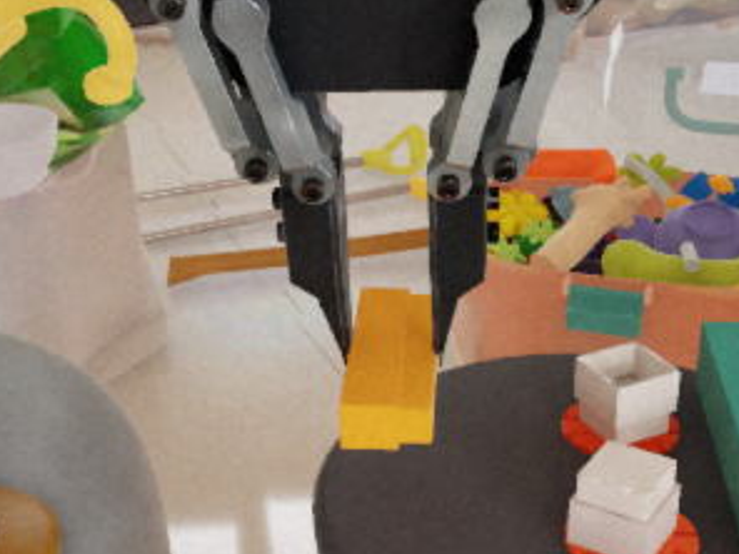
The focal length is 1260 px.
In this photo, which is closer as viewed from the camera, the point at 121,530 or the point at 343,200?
the point at 343,200

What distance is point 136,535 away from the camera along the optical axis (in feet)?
1.967

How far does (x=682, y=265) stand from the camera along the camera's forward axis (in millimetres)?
1063

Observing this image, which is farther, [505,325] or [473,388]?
[505,325]

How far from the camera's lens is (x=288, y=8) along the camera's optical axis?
257mm

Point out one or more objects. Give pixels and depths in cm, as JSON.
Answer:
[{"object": "white square block", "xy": [622, 375], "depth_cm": 36.9}, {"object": "orange narrow block", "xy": [380, 335], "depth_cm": 33.4}]

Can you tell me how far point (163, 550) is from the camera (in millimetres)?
640

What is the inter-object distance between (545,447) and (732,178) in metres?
0.934

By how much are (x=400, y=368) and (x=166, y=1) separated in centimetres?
11.4

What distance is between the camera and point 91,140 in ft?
3.746

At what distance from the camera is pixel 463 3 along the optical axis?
25.4 centimetres

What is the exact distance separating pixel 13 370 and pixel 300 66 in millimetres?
459

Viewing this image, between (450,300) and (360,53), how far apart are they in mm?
73

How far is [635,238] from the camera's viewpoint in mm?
1169

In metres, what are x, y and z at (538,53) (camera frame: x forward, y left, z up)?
(0.253, -0.033, 0.044)

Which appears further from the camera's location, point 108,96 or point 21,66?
point 21,66

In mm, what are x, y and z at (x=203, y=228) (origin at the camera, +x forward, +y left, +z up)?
(1529, 201, 59)

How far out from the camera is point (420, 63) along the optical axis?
0.263m
